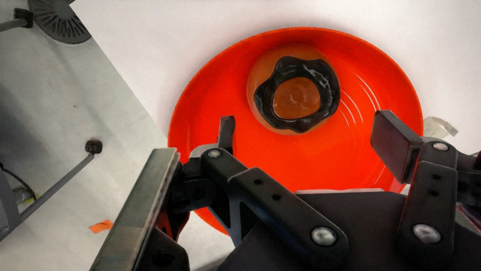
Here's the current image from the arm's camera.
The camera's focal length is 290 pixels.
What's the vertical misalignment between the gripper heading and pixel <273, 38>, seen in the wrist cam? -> 4.0 cm up.
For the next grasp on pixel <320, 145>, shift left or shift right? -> Right.
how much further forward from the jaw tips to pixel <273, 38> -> 3.7 cm.
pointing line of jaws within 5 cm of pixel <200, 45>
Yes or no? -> No.
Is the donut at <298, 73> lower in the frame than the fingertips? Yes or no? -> No.
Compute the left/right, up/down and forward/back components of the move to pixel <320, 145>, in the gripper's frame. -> 2.7 cm to the right; 4.1 cm down; 4.4 cm forward.
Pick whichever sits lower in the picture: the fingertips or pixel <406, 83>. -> The fingertips.
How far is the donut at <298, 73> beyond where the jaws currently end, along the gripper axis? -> 2.0 cm.
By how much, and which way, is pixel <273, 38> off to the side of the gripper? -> 1.4 cm to the left.
